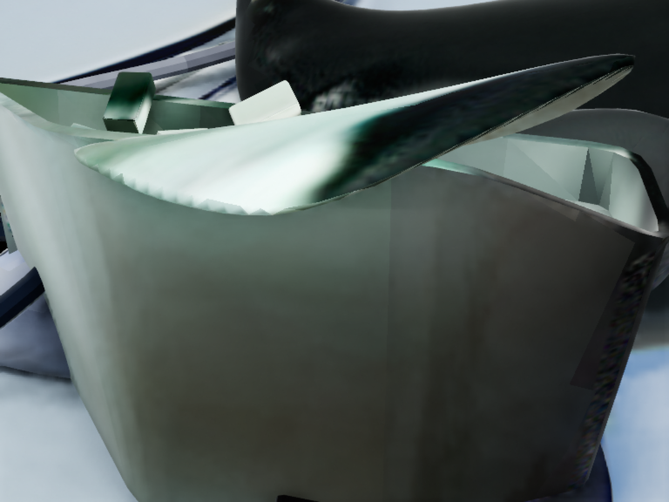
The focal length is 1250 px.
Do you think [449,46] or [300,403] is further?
[449,46]

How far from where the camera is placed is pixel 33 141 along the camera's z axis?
0.252 meters

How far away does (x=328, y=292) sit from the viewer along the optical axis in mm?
245

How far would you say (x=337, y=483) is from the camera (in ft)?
0.930

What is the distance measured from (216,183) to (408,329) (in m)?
0.063

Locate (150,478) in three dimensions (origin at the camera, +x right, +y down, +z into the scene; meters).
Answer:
(-0.044, 0.054, 0.297)

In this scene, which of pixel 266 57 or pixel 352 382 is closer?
pixel 352 382

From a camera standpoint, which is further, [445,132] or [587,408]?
[587,408]

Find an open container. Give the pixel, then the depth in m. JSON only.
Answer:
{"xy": [296, 339], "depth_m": 0.255}

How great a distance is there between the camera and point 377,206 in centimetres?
22.8

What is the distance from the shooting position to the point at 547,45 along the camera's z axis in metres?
0.345

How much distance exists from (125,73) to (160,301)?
0.081m

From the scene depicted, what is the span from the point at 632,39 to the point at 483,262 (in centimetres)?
13.2

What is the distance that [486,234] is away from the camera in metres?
0.232

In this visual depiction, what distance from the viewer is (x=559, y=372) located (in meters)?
0.266

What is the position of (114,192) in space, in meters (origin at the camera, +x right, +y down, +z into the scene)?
(-0.042, -0.011, 0.238)

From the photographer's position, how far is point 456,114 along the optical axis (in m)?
0.189

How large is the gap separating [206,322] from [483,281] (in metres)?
0.058
